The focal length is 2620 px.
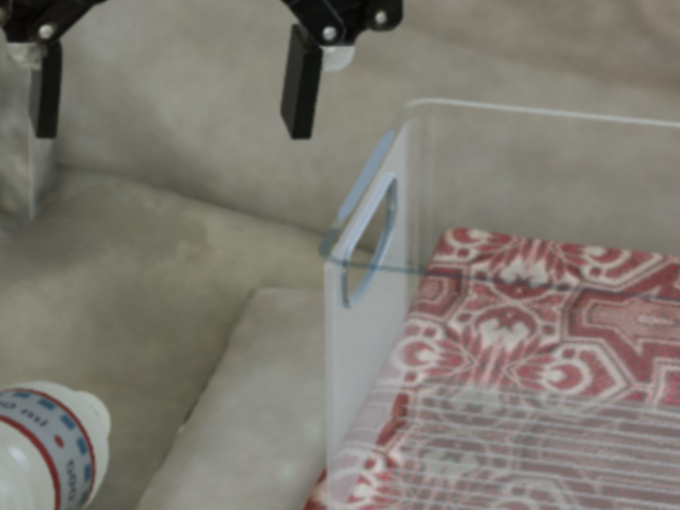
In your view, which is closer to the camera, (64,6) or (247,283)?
(64,6)

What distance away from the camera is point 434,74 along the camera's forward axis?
4.077 feet

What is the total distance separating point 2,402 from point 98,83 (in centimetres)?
24.4

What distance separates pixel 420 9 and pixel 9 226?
243 millimetres

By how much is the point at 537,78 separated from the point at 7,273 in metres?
0.271

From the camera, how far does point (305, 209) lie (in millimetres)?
1296

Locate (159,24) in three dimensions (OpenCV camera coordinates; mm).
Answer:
(-88, -111, 1269)

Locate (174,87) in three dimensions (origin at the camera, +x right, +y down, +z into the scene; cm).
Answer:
(-8.1, -8.2, 128.0)

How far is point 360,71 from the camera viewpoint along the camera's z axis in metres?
1.255

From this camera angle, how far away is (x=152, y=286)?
1278 millimetres

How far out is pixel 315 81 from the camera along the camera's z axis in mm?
932

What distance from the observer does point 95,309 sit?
4.157 feet

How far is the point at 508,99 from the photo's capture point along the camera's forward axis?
1238 millimetres

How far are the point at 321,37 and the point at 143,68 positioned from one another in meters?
0.372

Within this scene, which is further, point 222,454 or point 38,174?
point 38,174

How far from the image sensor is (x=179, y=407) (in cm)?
122.1

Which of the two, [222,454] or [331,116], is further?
[331,116]
